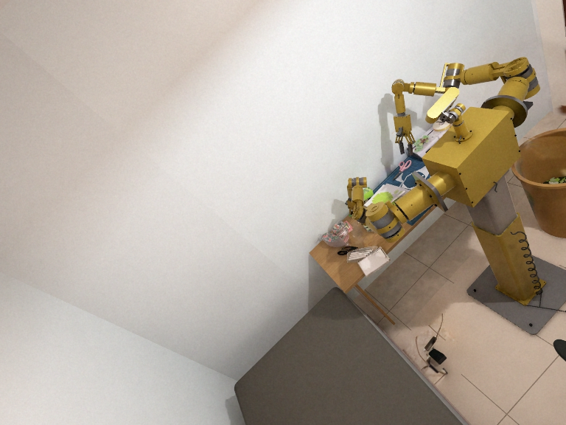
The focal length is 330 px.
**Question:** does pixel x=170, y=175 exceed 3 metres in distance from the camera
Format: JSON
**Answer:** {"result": false}

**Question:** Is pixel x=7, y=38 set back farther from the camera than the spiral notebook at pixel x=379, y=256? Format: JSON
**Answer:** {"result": false}

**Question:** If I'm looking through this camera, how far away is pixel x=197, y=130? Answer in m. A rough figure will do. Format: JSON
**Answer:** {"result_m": 1.7}

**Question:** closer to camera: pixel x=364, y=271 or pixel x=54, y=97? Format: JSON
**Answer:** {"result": "pixel x=54, y=97"}

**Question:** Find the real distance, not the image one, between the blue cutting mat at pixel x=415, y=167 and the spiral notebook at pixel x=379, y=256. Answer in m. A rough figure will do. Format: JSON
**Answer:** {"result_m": 0.7}

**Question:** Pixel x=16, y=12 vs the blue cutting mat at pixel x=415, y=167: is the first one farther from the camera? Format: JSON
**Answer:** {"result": false}

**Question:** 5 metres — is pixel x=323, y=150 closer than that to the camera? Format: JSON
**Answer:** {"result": true}

